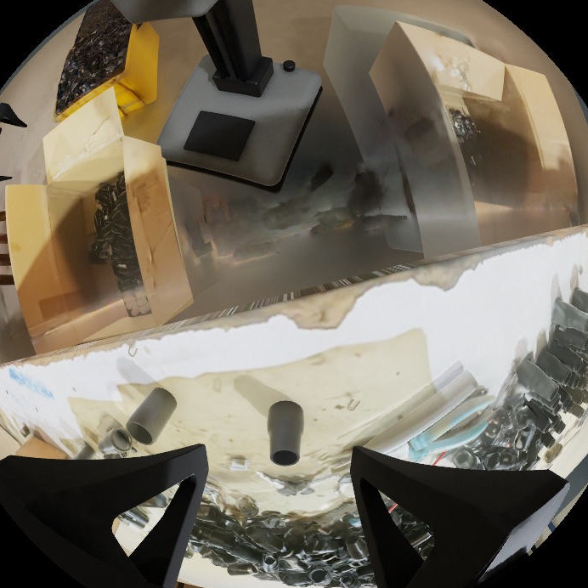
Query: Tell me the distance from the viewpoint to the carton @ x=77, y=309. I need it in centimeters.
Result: 45
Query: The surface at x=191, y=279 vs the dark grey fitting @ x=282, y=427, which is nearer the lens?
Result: dark grey fitting @ x=282, y=427
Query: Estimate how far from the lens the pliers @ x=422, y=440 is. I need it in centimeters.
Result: 16
